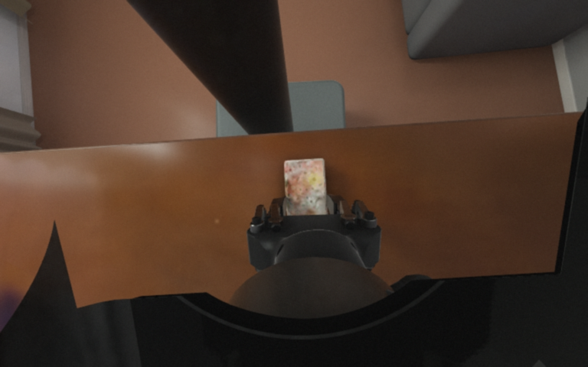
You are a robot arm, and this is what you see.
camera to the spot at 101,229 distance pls I'd say 268 mm.
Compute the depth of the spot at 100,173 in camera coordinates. The depth is 273 mm.
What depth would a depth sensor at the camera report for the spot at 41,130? Its depth is about 1089 mm.
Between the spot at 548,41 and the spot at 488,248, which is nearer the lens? I'd say the spot at 488,248.
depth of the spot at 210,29 144 mm, roughly.
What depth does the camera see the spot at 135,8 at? The camera is 137 mm from the spot at 135,8.
